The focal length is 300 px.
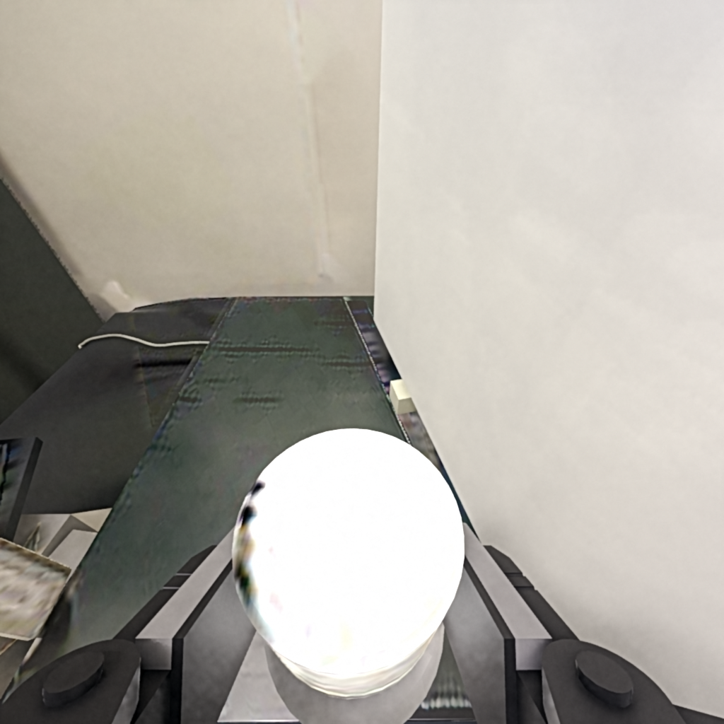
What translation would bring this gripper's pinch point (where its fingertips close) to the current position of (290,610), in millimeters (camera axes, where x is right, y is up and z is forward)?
(-8, 12, -26)

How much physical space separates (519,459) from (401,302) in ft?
0.61

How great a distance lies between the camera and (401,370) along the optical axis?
1.137ft

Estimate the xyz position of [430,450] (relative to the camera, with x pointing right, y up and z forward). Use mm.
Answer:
(73, -94, 323)

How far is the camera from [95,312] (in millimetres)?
932

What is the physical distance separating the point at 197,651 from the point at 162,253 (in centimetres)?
100.8

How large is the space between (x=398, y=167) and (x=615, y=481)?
0.26 meters

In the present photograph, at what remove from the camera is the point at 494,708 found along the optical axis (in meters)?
0.04

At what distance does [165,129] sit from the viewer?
664 millimetres

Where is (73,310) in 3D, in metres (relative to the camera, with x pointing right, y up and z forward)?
(-0.863, 0.153, 0.906)

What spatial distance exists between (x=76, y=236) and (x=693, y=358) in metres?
1.14

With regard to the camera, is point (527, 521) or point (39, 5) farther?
point (39, 5)

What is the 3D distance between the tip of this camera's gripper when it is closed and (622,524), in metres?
0.10

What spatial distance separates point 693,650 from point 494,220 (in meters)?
0.17

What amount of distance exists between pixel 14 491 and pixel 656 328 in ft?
1.48

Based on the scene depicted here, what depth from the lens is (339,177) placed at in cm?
75.2

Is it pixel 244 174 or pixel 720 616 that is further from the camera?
pixel 244 174

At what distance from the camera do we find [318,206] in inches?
31.13

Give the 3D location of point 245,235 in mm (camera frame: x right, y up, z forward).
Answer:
(-316, 343, 823)

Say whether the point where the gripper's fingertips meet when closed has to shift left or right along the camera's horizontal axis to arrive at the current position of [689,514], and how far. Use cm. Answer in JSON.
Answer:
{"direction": "right", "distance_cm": 9.8}

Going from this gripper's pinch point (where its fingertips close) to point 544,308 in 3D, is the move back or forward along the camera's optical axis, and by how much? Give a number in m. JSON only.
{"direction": "forward", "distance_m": 0.054}

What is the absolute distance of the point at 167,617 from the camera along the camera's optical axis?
45mm

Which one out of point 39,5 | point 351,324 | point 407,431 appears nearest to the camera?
point 407,431

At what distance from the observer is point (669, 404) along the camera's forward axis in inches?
3.47

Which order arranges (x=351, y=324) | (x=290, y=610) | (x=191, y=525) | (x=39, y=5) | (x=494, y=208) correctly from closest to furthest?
(x=290, y=610) → (x=494, y=208) → (x=191, y=525) → (x=351, y=324) → (x=39, y=5)

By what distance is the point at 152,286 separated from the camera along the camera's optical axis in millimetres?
895
